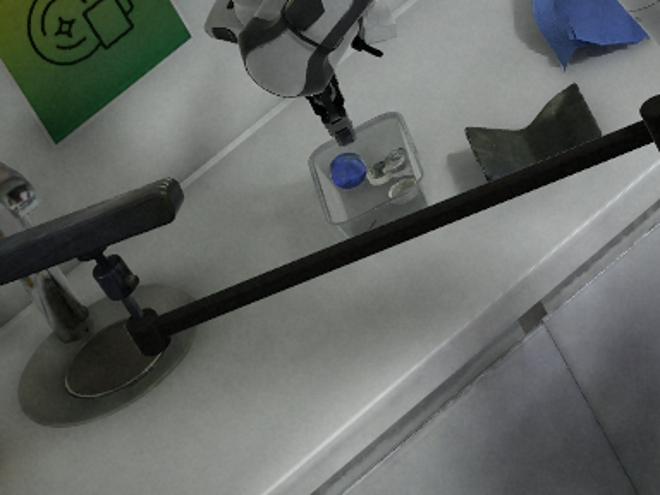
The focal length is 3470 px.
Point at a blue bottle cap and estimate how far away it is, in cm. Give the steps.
Position in the image: (349, 169)
Opposite edges: (330, 171), (365, 171)
Span in pixels = 365 - 330 = 35 px
True span ~ 3.9 cm
Distance from the camera = focal length * true span / span in pixels = 3470 * 3.9 / 35 = 386.7 cm
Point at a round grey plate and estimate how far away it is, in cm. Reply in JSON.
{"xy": [102, 361], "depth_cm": 373.9}
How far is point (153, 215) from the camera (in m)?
2.84
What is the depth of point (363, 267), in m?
3.67
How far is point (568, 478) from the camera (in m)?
3.63
